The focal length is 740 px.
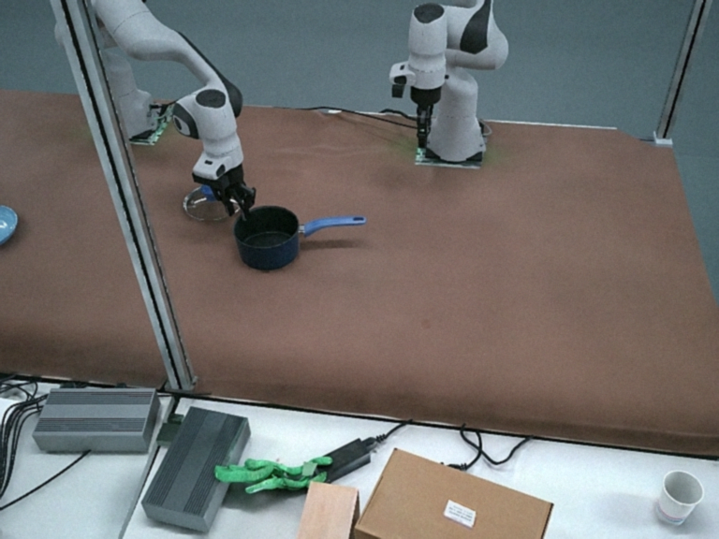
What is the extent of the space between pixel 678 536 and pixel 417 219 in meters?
1.022

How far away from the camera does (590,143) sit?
2.294 metres

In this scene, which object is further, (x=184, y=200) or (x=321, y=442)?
(x=184, y=200)

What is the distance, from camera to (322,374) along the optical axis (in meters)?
1.659

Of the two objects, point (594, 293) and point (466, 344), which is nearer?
point (466, 344)

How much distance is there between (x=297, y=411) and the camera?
5.326 ft

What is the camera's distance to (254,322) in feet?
5.848

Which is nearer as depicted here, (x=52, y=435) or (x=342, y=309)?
(x=52, y=435)

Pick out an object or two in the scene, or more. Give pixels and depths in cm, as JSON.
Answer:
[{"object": "dark grey power supply", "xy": [191, 449], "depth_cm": 145.7}, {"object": "green cloth", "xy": [258, 471], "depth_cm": 139.5}, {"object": "paper cup", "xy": [689, 488], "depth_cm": 137.0}, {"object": "dark blue pot", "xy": [261, 232], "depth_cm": 201.6}]

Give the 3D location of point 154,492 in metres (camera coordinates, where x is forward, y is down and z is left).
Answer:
(1.390, 0.417, 0.382)

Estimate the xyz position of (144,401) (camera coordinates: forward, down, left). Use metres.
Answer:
(1.549, 0.276, 0.447)

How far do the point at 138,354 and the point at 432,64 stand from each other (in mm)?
956

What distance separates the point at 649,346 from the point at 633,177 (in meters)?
0.660

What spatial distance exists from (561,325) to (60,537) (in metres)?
1.156

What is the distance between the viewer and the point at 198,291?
6.120 feet

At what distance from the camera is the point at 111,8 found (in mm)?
1750

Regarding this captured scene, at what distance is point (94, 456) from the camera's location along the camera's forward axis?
152.8 cm

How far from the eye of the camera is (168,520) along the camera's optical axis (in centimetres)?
139.9
